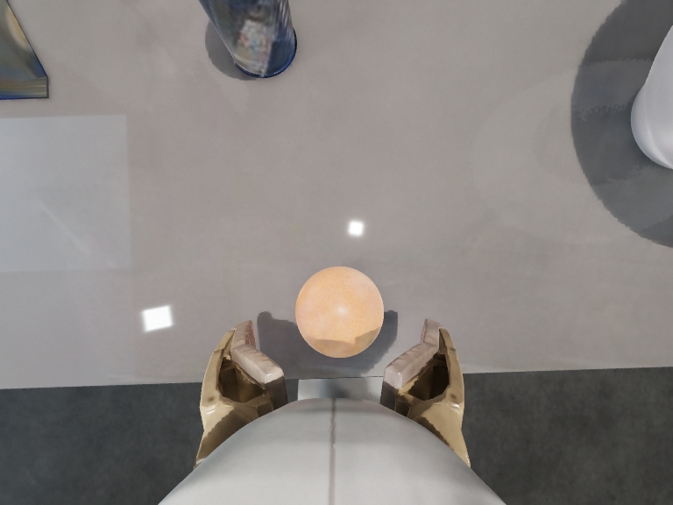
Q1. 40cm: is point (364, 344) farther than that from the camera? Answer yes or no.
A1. no

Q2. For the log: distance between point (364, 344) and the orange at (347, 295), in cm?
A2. 4.7cm

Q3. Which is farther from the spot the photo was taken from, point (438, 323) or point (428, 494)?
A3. point (438, 323)

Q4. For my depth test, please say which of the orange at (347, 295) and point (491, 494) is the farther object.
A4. the orange at (347, 295)

